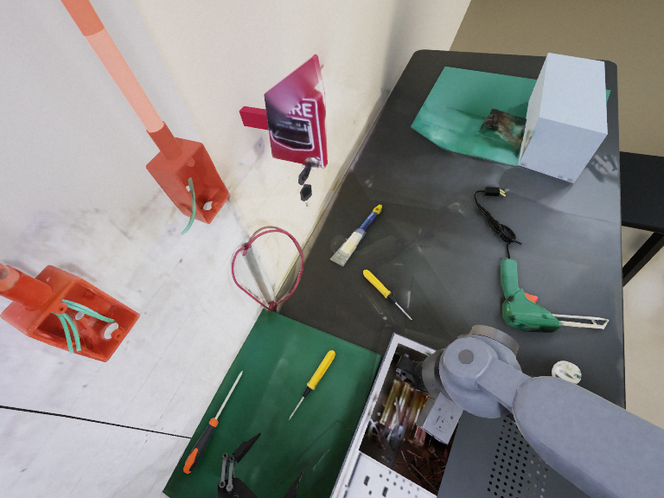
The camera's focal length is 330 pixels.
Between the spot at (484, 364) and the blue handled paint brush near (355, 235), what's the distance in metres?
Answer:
The vector from the spot at (484, 364) to the blue handled paint brush near (355, 235) has a length of 0.594 m.
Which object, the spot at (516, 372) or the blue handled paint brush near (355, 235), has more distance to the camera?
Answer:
In terms of distance to the camera, between the spot at (516, 372) and the blue handled paint brush near (355, 235) the larger belongs to the blue handled paint brush near (355, 235).
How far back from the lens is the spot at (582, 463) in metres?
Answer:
The distance between the lens and the spot at (582, 463) is 0.295 m.
